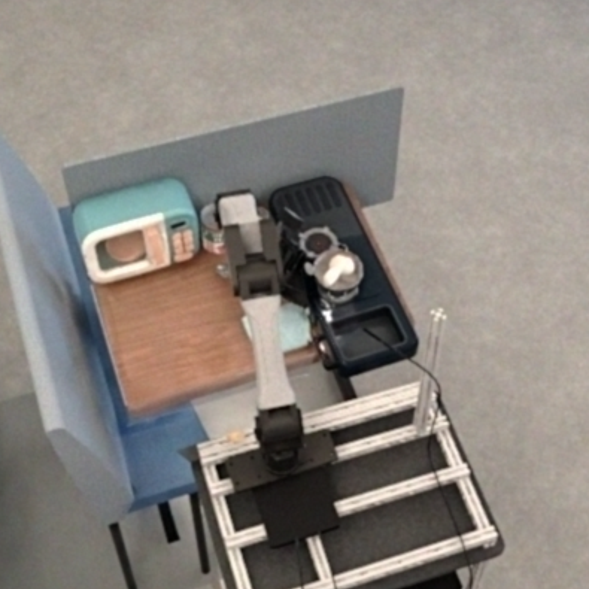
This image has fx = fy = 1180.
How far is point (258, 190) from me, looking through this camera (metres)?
2.52 meters
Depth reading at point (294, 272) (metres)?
2.32 meters
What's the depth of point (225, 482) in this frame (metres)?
2.17 meters
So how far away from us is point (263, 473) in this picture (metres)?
2.17 meters
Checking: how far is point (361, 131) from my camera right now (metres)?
2.48 meters
